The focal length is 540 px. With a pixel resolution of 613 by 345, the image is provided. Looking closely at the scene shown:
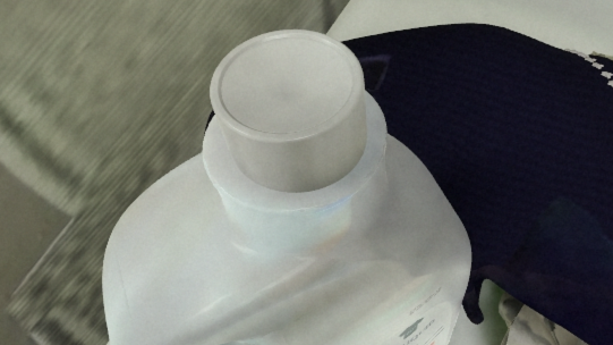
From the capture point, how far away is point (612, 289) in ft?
0.92

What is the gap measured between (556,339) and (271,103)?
0.28 metres

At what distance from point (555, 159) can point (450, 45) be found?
97mm

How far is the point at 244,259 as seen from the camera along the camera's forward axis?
19.1cm

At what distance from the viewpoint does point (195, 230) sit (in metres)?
0.20

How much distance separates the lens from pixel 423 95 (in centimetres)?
33.0

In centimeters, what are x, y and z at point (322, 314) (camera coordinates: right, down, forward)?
(0.6, 5.4, 20.6)

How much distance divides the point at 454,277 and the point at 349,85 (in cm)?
12.3

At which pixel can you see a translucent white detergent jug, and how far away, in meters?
(209, 252), 0.198 meters

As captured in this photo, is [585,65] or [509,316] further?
[509,316]

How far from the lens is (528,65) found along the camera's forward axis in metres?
0.30

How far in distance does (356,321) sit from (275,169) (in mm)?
79

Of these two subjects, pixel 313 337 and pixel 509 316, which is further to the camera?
pixel 509 316

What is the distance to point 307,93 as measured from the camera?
16.2 cm

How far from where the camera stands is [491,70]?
299 mm

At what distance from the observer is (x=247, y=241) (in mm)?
192

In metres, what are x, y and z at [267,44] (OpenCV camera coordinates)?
(-0.012, -0.040, 0.172)

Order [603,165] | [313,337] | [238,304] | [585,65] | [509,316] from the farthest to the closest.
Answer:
[509,316] → [585,65] → [603,165] → [313,337] → [238,304]
